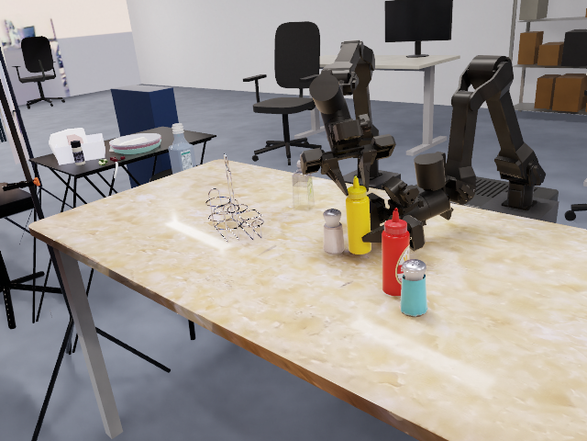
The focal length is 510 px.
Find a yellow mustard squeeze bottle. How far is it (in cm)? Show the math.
Location: (355, 214)
Opposite edges: (346, 225), (370, 224)
Span in the image = √((370 - 346)² + (225 - 224)²) = 24 px
Real span ≈ 4.7 cm
Distance from the camera = focal length × real span / span in the image = 510 × 4.7 / 24 = 99.9 cm
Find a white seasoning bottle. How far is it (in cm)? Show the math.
Location: (329, 237)
Opposite edges: (332, 226), (334, 254)
Span in the image = √((334 - 332)² + (254 - 226)²) = 28 px
Real span ≈ 6.0 cm
Distance from the camera = focal length × real span / span in the image = 510 × 6.0 / 28 = 109.3 cm
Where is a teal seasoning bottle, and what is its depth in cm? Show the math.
Location: (415, 305)
Opposite edges: (401, 296), (426, 295)
Span in the image = √((426 - 401)² + (296 - 295)²) = 25 px
Real span ≈ 4.0 cm
Distance from the camera = focal length × real span / span in the image = 510 × 4.0 / 25 = 81.6 cm
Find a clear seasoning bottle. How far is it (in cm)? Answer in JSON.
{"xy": [303, 182], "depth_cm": 126.6}
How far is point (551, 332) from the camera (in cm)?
76.9
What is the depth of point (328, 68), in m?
1.04
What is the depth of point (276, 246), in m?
1.12
